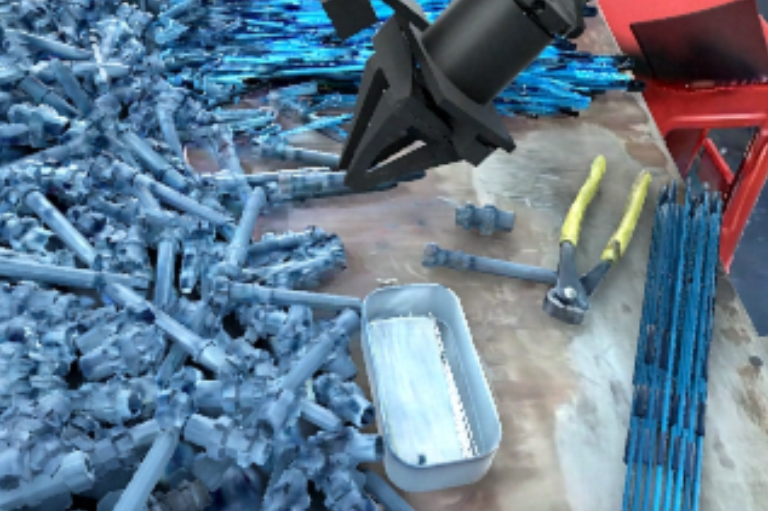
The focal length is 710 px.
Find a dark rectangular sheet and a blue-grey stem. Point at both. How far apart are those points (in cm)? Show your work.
Dark rectangular sheet: pixel (715, 44), depth ≈ 119.1 cm
Blue-grey stem: pixel (321, 180), depth ≈ 45.9 cm
Difference in the image plane ≈ 68.4 cm
Depth difference = 119.1 - 45.9 = 73.2 cm
Total distance = √(difference in the image plane² + depth difference²) = √(68.4² + 73.2²) = 100.2 cm
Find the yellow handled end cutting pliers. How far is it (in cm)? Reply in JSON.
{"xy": [568, 301], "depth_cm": 47.2}
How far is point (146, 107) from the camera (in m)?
0.537
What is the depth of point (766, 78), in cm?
114.9
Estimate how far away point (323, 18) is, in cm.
57.8
